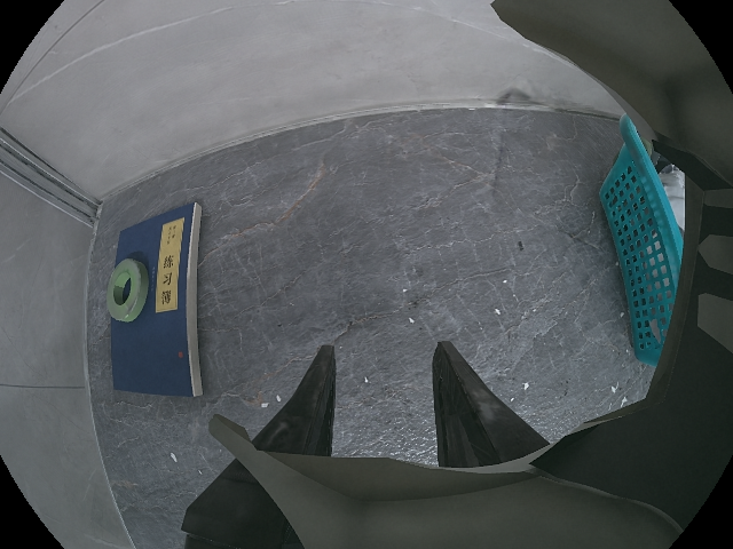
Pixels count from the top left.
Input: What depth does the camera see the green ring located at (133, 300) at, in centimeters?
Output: 20.3
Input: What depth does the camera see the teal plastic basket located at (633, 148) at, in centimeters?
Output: 13.7
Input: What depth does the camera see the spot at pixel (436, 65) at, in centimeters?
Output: 24.5
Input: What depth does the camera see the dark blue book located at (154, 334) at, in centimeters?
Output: 20.8
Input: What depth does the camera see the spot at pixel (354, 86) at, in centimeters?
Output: 26.5
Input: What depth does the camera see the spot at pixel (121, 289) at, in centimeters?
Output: 22.0
